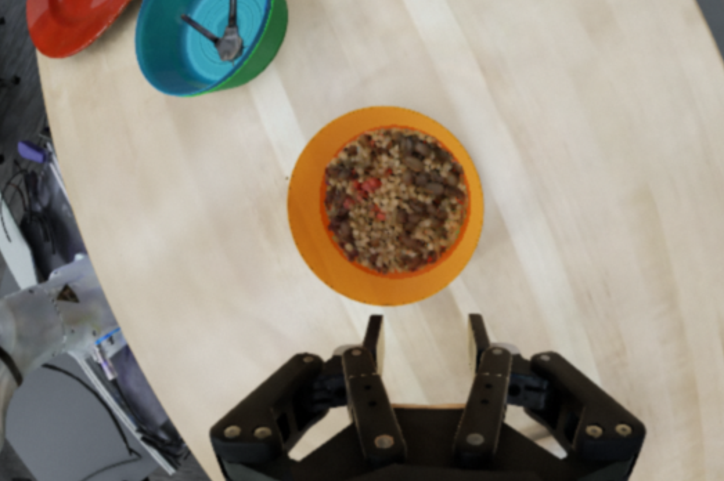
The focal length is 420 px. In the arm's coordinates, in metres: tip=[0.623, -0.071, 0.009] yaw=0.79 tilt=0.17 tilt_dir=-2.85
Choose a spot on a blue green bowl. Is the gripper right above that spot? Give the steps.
Blue green bowl: at (184, 51)
Going straight down, the gripper lands at: (443, 281)
Offset right in the picture ≈ -0.204 m
Offset up in the picture ≈ 0.183 m
Picture right, in the arm's axes = (cos(yaw), sin(yaw)) = (cos(0.79), sin(0.79)) = (0.704, 0.710)
Picture up, in the arm's axes = (-sin(yaw), cos(yaw)) = (-0.710, 0.704)
Move = offset right × picture right + offset up × picture up = -0.204 × (0.704, 0.710) + 0.183 × (-0.710, 0.704) = (-0.274, -0.016) m
New position = tip + move = (0.623, -0.071) + (-0.274, -0.016) = (0.349, -0.087) m
Distance to move = √((-0.274)² + (-0.016)²) = 0.274 m
Lined up (within 0.02 m)? 0.274 ≥ 0.02, so no
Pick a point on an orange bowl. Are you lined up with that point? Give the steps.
Orange bowl: at (355, 278)
Going straight down, the gripper lands at: (443, 281)
Offset right in the picture ≈ -0.056 m
Offset up in the picture ≈ 0.008 m
Picture right, in the arm's axes = (cos(yaw), sin(yaw)) = (cos(0.79), sin(0.79)) = (0.704, 0.710)
Picture up, in the arm's axes = (-sin(yaw), cos(yaw)) = (-0.710, 0.704)
Move = offset right × picture right + offset up × picture up = -0.056 × (0.704, 0.710) + 0.008 × (-0.710, 0.704) = (-0.045, -0.034) m
New position = tip + move = (0.623, -0.071) + (-0.045, -0.034) = (0.578, -0.105) m
Distance to move = √((-0.045)² + (-0.034)²) = 0.056 m
Lined up (within 0.02 m)? 0.056 ≥ 0.02, so no
